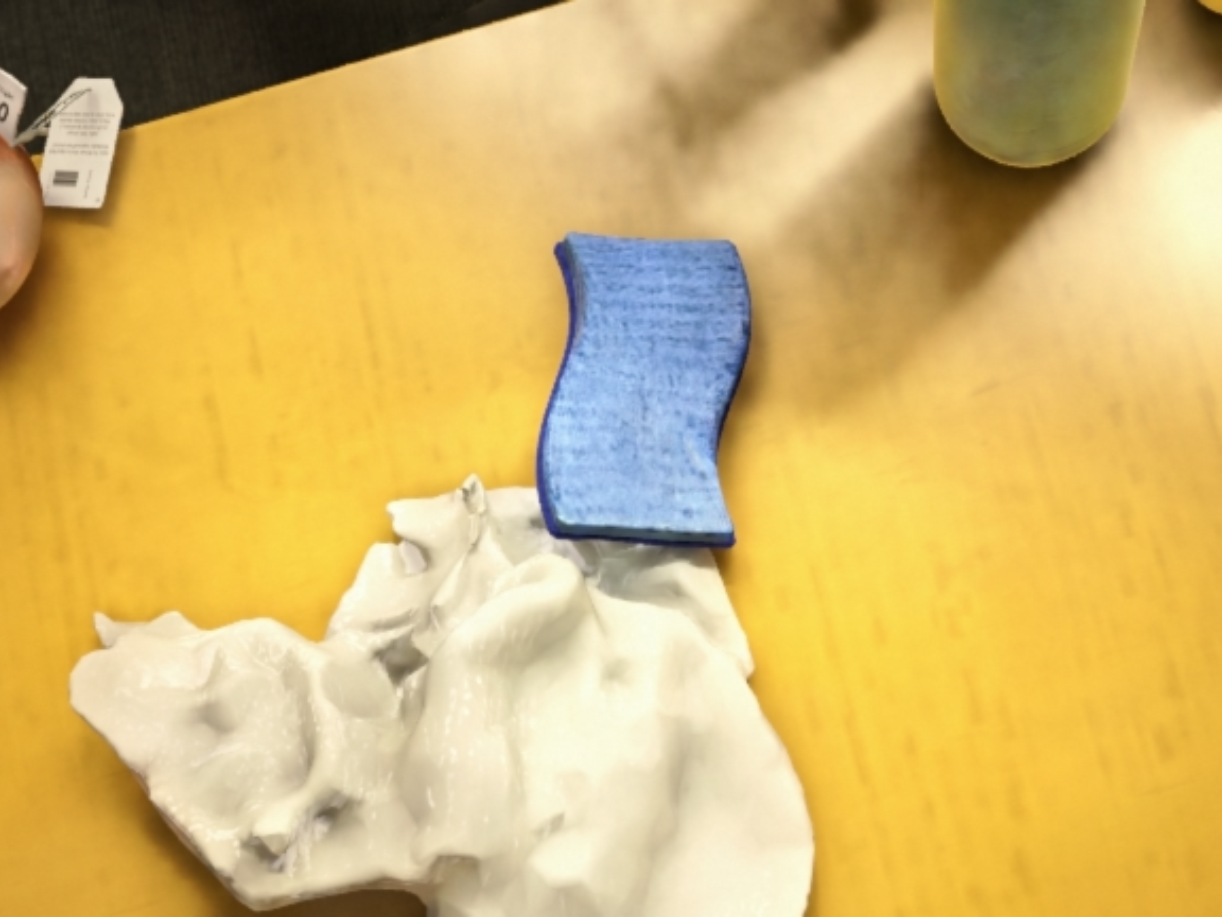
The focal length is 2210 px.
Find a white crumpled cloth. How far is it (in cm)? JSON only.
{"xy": [351, 756], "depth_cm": 71.8}
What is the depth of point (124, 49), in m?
1.700
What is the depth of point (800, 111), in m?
0.810
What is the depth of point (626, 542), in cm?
75.9
